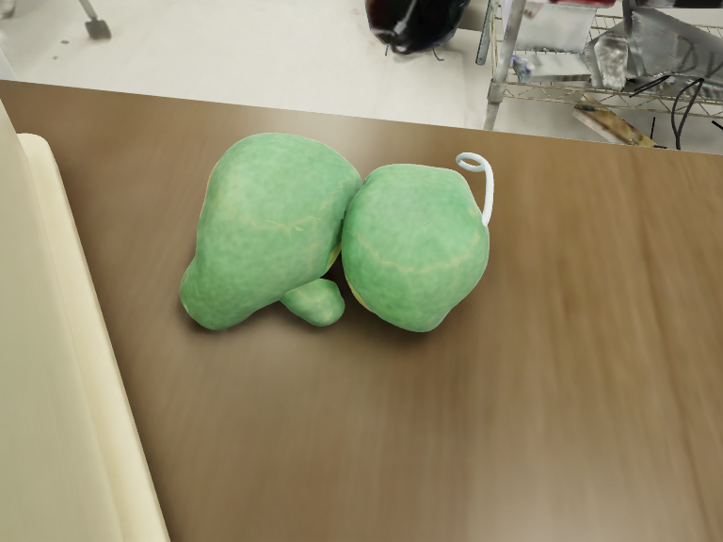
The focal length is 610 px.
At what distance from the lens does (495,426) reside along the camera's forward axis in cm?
12.7

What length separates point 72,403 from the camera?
0.097 metres

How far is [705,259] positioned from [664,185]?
29 mm

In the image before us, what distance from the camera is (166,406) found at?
0.415ft

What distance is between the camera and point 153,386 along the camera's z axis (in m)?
0.129

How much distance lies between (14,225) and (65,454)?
44mm

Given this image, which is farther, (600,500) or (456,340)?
(456,340)

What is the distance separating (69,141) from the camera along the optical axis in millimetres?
180

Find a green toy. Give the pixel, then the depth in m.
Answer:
(426, 265), 0.119 m

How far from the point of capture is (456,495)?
0.117m

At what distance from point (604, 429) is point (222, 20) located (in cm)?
170.2

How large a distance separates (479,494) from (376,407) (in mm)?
27

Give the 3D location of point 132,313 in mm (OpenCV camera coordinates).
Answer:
(-53, 10, 141)

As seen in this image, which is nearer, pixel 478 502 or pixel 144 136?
pixel 478 502

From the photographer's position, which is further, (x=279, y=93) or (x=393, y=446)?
(x=279, y=93)

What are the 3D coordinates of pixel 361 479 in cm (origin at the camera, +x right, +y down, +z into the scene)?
(0.0, 4.0, 11.8)

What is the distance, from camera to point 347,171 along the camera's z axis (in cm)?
13.2

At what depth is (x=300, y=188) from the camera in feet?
0.415
